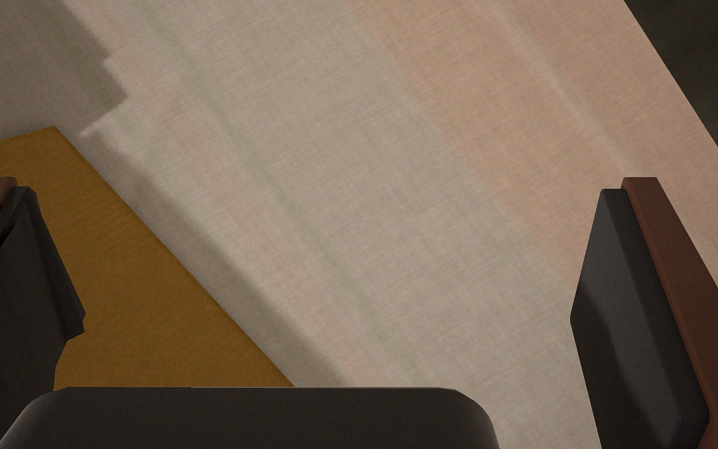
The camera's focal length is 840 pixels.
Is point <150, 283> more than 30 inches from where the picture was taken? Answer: No
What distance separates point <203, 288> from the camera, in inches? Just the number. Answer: 17.5
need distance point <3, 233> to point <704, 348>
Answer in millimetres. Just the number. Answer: 80
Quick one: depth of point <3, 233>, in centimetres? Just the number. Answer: 10.1
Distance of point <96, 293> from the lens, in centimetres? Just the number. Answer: 40.7
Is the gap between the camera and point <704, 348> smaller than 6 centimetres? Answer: No
